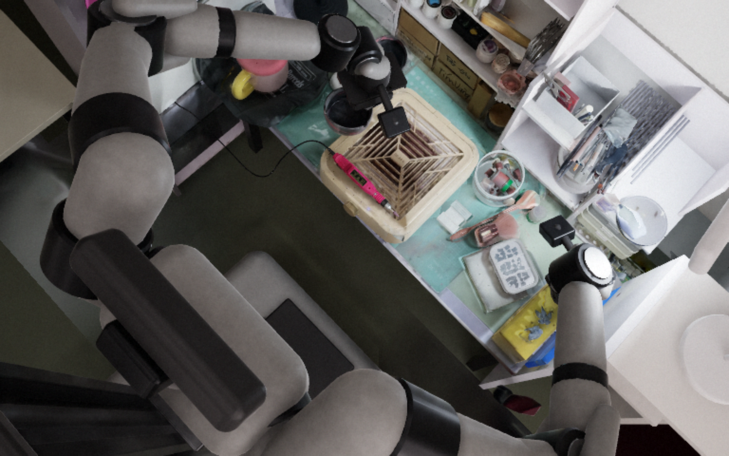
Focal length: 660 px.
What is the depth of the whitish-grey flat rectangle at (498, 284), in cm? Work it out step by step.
Physical size: about 11.1 cm
Edge pixels: (480, 249), (508, 304)
Size in pixels = sqrt((508 - 480)^2 + (304 - 249)^2) = 62 px
Distance from the camera = focal length * physical size / size in pixels = 660 * 11.1 / 62 = 118.2 cm
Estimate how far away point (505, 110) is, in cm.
127.1
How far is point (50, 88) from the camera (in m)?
1.309
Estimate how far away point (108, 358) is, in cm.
47.8
